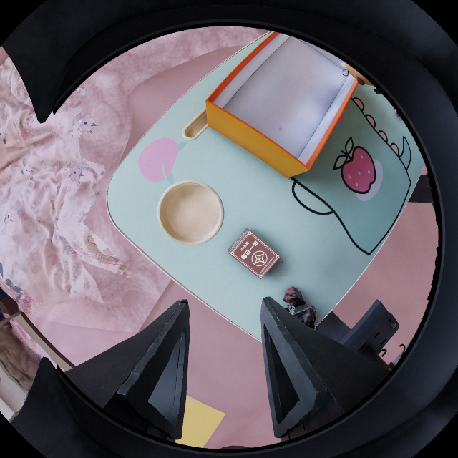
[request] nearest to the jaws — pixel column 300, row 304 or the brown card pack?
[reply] The brown card pack.
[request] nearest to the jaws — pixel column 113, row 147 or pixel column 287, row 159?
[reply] Pixel column 287, row 159.
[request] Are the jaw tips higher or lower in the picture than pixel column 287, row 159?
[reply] Lower.
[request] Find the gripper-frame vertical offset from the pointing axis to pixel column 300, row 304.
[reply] Down 0.117 m.
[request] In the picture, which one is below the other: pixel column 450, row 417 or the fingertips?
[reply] Pixel column 450, row 417.
